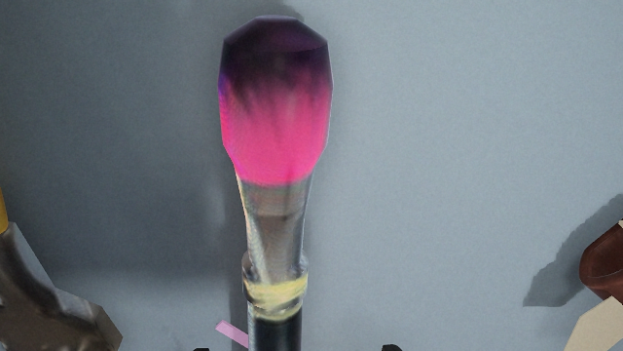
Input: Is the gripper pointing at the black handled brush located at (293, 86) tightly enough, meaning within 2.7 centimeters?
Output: nope
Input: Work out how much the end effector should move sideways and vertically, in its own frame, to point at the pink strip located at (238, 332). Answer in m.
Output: The alignment correction needed for the pink strip located at (238, 332) in gripper coordinates is 0.017 meters to the left and 0.019 meters down.
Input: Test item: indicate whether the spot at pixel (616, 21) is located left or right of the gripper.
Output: The answer is right.
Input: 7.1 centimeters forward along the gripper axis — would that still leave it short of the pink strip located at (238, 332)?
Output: nope
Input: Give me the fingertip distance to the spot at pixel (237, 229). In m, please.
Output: It measures 0.038 meters.
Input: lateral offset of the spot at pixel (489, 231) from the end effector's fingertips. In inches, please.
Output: 2.0 inches to the right to line up with the spot at pixel (489, 231).
